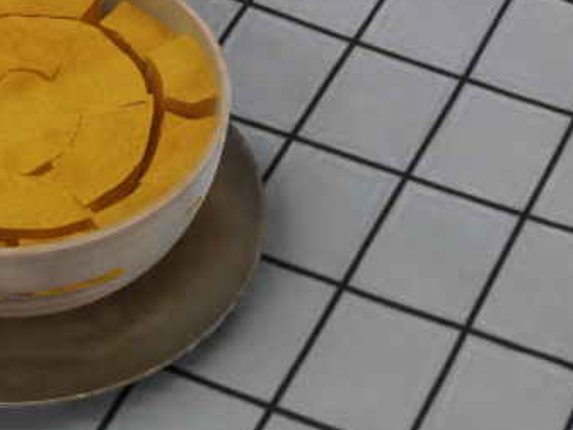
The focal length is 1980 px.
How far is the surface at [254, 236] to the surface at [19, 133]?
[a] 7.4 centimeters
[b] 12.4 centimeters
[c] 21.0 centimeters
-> [a]
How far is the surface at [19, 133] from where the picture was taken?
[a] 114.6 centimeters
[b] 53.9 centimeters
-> [b]
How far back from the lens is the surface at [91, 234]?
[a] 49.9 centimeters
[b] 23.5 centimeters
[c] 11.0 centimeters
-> [a]
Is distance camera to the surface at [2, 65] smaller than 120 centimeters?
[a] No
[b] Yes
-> [b]
